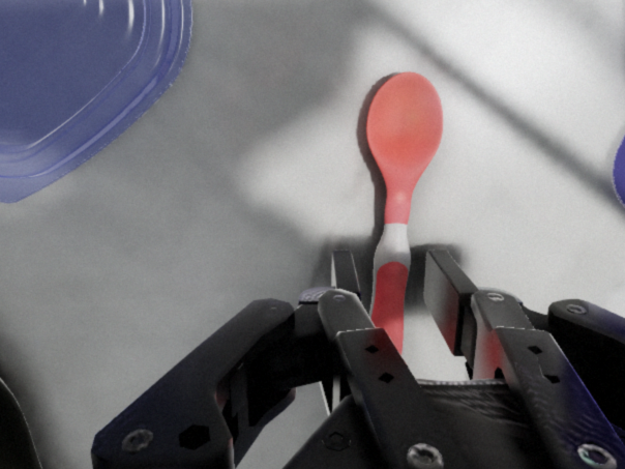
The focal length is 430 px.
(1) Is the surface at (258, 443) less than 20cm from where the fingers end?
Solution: yes
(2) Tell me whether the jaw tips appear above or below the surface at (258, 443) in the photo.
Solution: above
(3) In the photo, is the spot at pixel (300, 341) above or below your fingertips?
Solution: below
